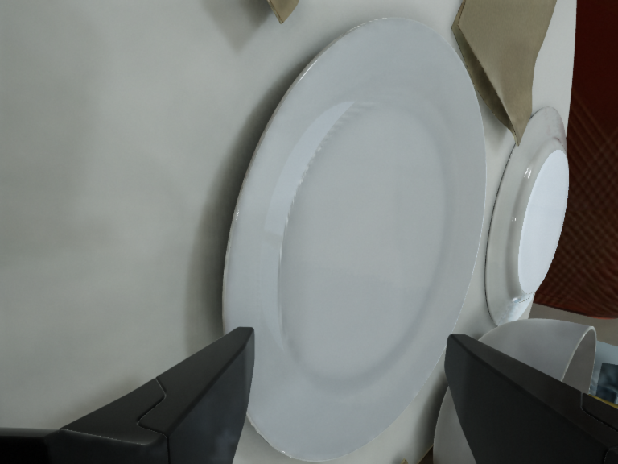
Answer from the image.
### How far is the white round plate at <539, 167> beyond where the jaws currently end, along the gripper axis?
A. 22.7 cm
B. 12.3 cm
A

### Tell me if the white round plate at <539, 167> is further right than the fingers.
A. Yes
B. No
A

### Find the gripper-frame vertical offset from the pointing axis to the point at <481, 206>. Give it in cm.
0.8 cm up

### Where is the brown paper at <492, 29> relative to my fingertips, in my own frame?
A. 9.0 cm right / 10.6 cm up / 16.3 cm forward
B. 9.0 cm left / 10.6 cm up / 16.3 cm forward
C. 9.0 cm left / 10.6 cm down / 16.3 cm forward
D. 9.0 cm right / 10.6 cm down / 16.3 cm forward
A

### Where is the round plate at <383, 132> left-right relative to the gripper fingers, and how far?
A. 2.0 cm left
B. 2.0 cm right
B

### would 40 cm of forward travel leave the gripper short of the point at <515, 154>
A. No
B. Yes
A

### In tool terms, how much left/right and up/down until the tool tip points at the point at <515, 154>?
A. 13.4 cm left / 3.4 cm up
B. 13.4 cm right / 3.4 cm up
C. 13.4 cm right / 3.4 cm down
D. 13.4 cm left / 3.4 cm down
B

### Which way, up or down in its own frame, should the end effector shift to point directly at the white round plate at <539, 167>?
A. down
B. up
B

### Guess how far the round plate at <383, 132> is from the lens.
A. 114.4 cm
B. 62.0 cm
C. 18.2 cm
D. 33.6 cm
C

